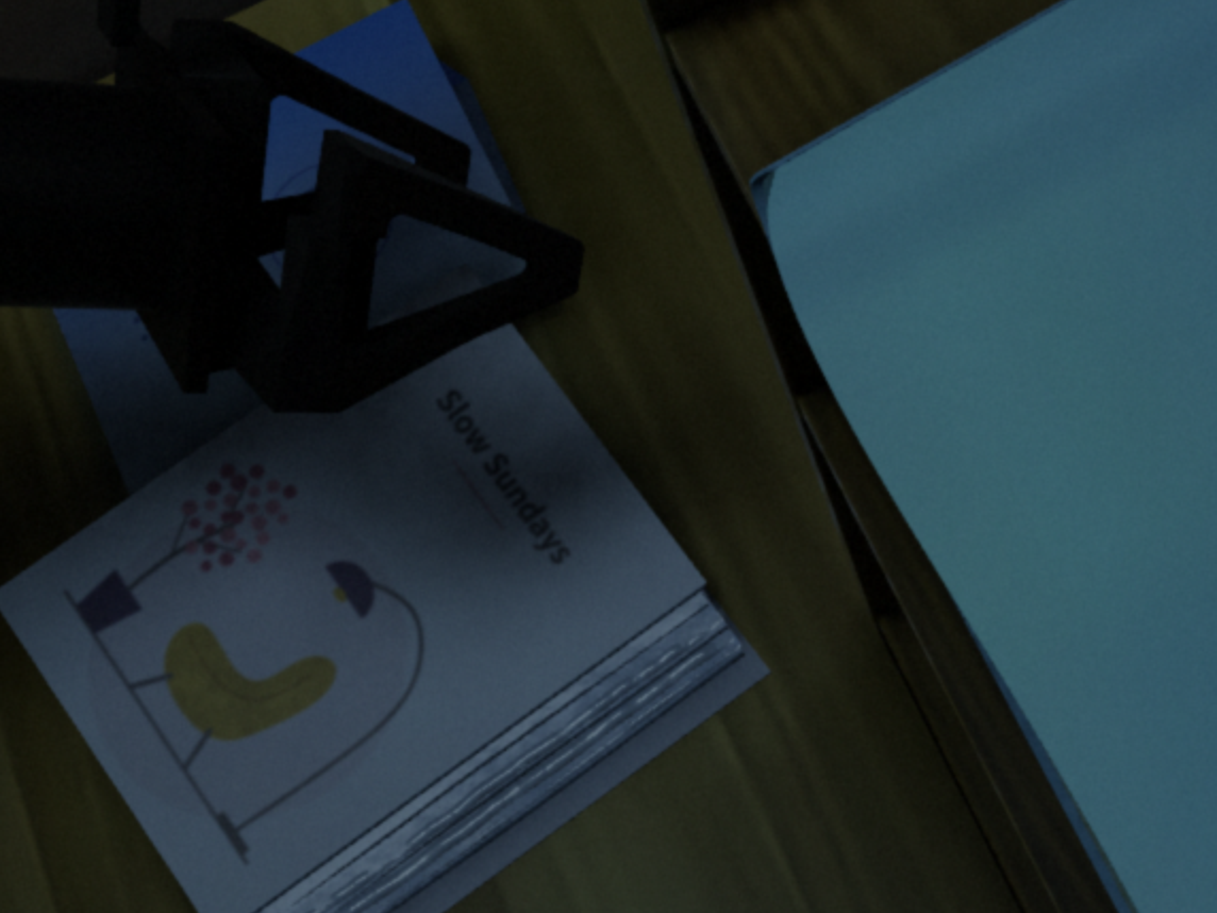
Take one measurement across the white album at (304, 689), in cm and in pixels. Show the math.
Physical span ~ 18.3 cm
Edge pixels: (134, 815), (615, 461)
Span in pixels = sqrt((615 - 134)**2 + (815 - 461)**2) = 597 px
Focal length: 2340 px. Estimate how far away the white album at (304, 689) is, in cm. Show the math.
Depth = focal length * physical span / span in pixels = 2340 * 18.3 / 597 = 71.7 cm
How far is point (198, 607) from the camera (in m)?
0.732
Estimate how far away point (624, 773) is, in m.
0.722
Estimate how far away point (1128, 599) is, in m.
0.352
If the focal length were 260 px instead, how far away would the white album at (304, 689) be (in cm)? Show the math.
Depth = focal length * physical span / span in pixels = 260 * 18.3 / 597 = 8.0 cm
